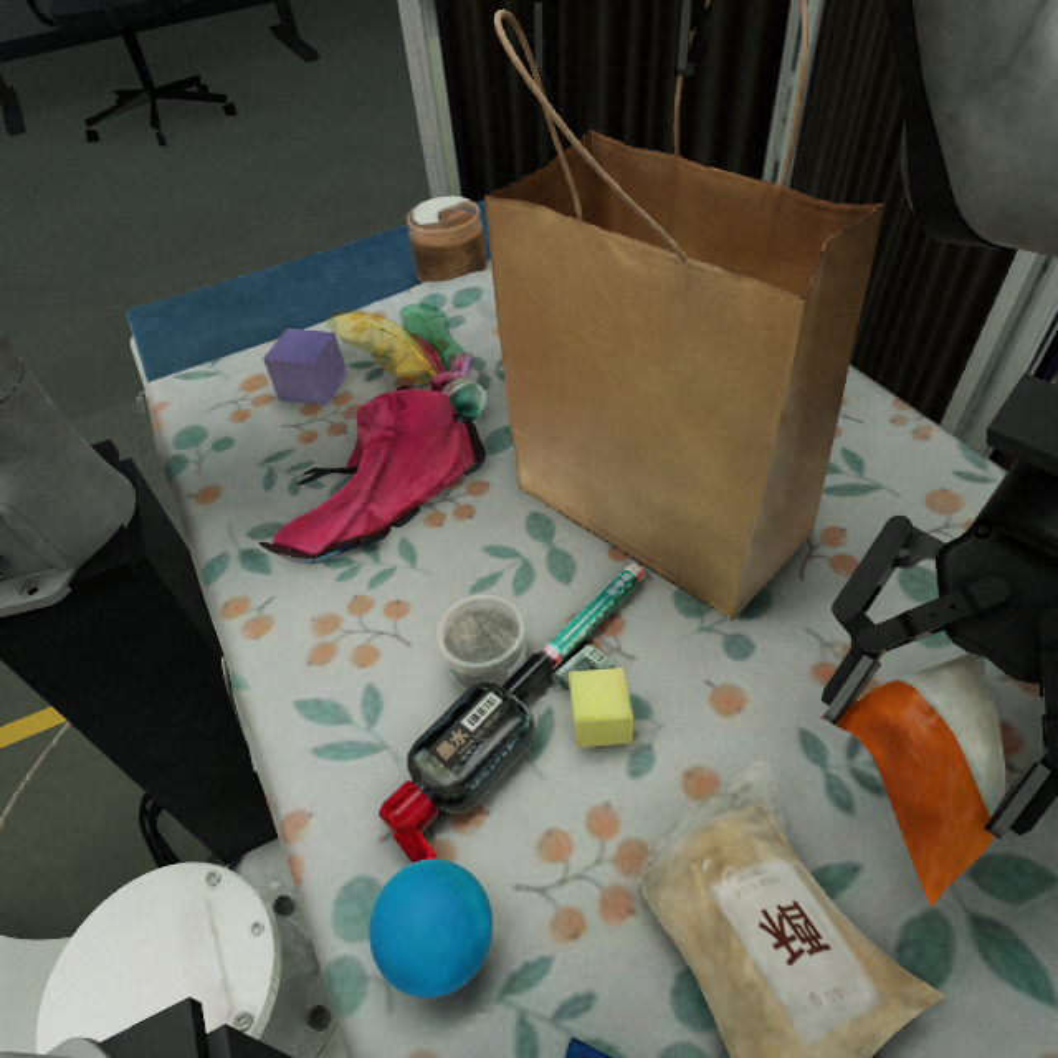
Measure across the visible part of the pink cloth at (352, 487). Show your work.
Physical size ~ 19.7 cm
Edges: (269, 551), (454, 410)
Size in pixels = sqrt((454 - 269)**2 + (551 - 410)**2) = 233 px
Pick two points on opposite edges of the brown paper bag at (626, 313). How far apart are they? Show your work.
Physical size ~ 22.4 cm
Edges: (497, 318), (862, 306)
Size in pixels = sqrt((862 - 497)**2 + (318 - 306)**2) = 365 px
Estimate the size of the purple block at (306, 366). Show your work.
Physical size ~ 7.7 cm
Edges: (264, 363), (345, 369)
Size in pixels = sqrt((345 - 264)**2 + (369 - 363)**2) = 81 px
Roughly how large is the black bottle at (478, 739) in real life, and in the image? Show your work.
Physical size ~ 7.9 cm
Edges: (424, 793), (519, 699)
Size in pixels = sqrt((519 - 424)**2 + (793 - 699)**2) = 134 px
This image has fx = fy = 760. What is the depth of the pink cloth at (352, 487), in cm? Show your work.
Depth = focal length * physical size / size in pixels = 760 * 19.7 / 233 = 64.3 cm
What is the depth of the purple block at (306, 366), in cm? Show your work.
Depth = focal length * physical size / size in pixels = 760 * 7.7 / 81 = 72.2 cm
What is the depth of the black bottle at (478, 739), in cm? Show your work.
Depth = focal length * physical size / size in pixels = 760 * 7.9 / 134 = 44.8 cm
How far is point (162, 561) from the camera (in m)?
0.67
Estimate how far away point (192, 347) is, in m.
0.82
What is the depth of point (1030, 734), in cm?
46.3
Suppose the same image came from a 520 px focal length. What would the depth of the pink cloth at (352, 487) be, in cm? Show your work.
Depth = focal length * physical size / size in pixels = 520 * 19.7 / 233 = 44.0 cm
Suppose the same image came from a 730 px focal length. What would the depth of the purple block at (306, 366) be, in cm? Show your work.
Depth = focal length * physical size / size in pixels = 730 * 7.7 / 81 = 69.4 cm
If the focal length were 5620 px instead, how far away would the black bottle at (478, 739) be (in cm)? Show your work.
Depth = focal length * physical size / size in pixels = 5620 * 7.9 / 134 = 331.3 cm
